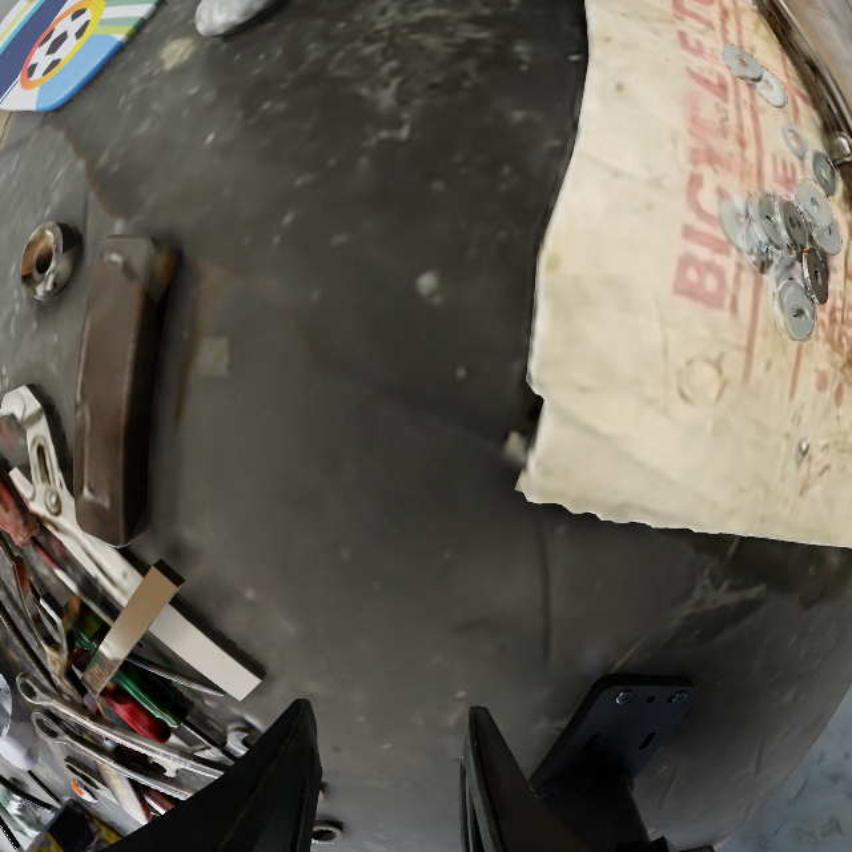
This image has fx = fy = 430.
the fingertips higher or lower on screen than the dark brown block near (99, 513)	lower
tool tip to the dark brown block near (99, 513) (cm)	15.7
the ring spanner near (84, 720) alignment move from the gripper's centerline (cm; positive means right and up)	(-19.5, -11.9)
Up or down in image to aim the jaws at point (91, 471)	up
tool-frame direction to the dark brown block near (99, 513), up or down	up
